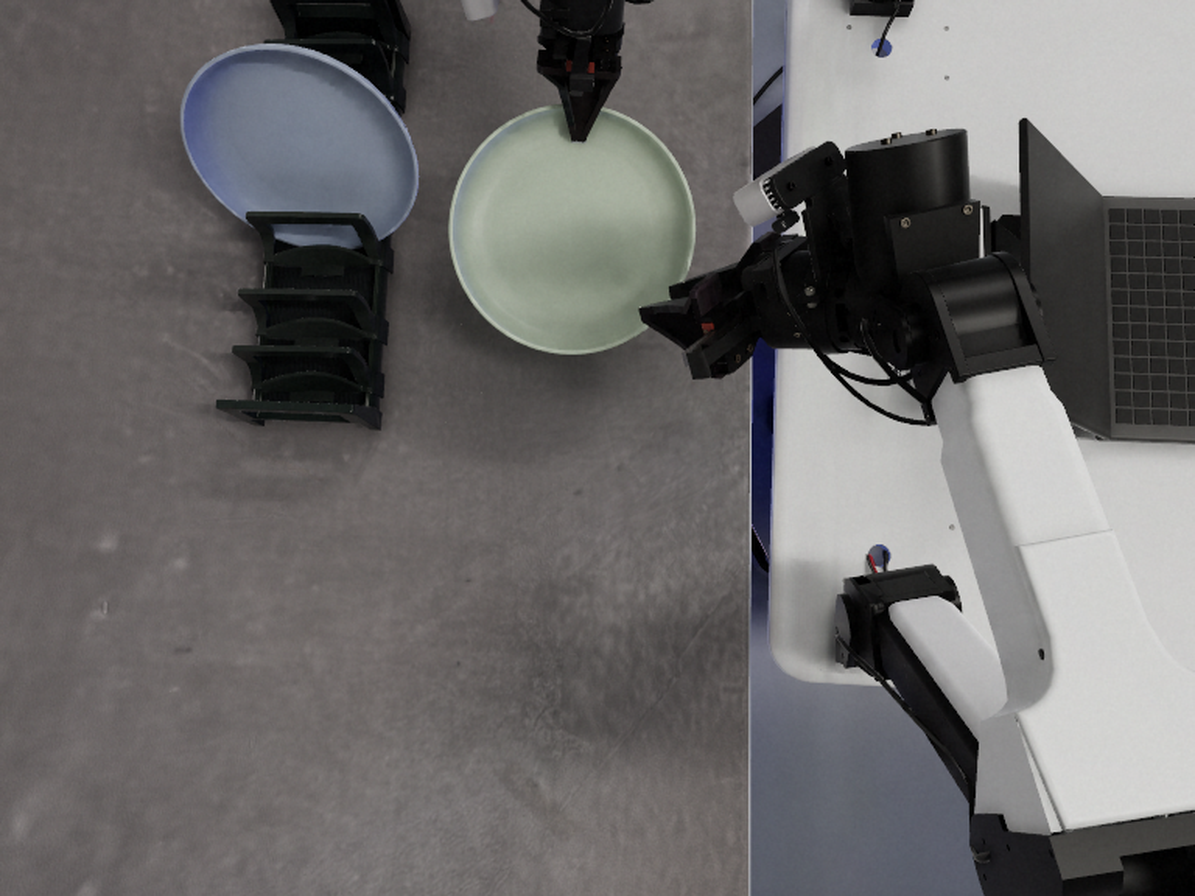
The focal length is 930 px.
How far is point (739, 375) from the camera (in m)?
0.830
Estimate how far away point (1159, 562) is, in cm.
78.3
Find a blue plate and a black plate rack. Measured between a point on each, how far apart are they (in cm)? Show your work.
Blue plate: at (313, 145), depth ≈ 79.6 cm
Black plate rack: at (336, 310), depth ≈ 84.6 cm
Gap across the image ≈ 13.4 cm
Depth gap = 84.6 - 79.6 = 5.0 cm
Distance = √(gap across the image² + depth gap²) = √(13.4² + 5.0²) = 14.3 cm
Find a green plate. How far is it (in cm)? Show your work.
Pixel: (540, 217)
Opposite edges: (493, 326), (647, 129)
Size in the image = √((647 - 493)² + (326 - 129)²) = 250 px
Real size ≈ 19.8 cm
Distance from the camera = focal length × real size / size in the image = 930 × 19.8 / 250 = 73.7 cm
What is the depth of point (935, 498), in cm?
80.3
